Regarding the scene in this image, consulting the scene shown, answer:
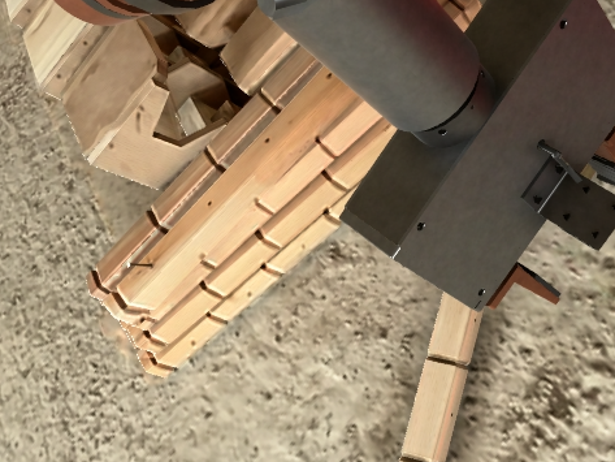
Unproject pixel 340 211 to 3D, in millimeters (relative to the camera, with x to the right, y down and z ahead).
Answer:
(28, -17, 615)

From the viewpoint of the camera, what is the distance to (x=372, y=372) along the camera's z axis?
0.567 meters

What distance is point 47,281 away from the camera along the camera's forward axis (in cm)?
82.1

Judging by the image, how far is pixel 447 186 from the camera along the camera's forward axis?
0.312 metres

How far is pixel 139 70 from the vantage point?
55.8 centimetres

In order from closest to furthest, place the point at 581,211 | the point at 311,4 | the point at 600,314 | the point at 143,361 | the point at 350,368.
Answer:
the point at 311,4 → the point at 581,211 → the point at 600,314 → the point at 350,368 → the point at 143,361

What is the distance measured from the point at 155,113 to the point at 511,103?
0.327 metres

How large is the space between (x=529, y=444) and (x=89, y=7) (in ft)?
1.287

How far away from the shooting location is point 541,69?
12.25 inches

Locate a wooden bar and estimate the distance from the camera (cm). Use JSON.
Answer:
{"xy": [264, 242], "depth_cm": 60.8}

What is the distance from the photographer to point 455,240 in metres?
0.331

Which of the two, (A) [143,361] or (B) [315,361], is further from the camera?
(A) [143,361]

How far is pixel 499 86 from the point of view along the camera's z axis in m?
0.310

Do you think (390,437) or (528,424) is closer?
(528,424)

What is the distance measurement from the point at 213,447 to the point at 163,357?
0.308ft

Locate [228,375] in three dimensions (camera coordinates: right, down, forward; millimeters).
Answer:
(-71, 130, 642)

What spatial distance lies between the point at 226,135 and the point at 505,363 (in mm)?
286

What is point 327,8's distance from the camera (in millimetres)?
243
